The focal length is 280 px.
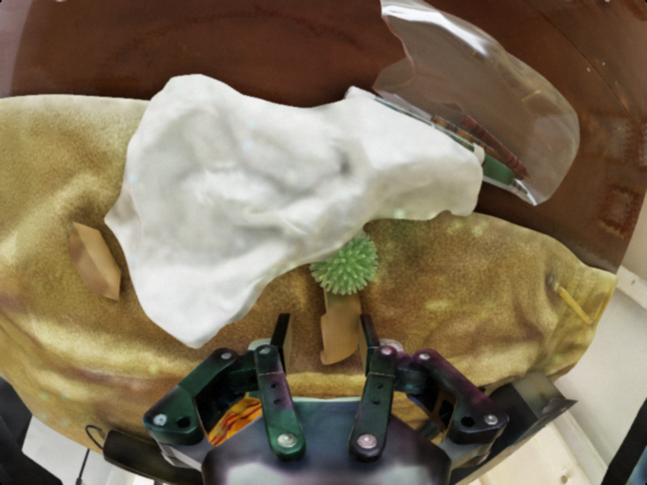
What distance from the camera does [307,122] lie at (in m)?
0.11

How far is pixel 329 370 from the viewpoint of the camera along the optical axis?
197 mm

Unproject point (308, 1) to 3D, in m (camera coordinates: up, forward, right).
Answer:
(0.139, 0.117, -0.009)

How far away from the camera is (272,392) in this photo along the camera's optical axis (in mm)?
92

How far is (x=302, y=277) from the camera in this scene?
6.80 inches

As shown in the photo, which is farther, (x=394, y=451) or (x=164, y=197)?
(x=164, y=197)

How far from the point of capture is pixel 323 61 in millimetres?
134

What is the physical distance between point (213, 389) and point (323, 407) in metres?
0.06

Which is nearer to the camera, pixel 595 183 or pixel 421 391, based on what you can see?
pixel 421 391

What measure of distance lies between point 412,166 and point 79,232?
0.20 m

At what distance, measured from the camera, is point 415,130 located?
0.348 ft

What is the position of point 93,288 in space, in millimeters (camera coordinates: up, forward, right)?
(-32, 144, -159)

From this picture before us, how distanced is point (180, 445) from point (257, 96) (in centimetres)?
16.9

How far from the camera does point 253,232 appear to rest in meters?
0.12

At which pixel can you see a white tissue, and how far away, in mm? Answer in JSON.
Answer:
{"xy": [257, 170], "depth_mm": 108}

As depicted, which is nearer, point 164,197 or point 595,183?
point 164,197

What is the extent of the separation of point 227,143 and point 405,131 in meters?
0.07

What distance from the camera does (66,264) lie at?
14.9 centimetres
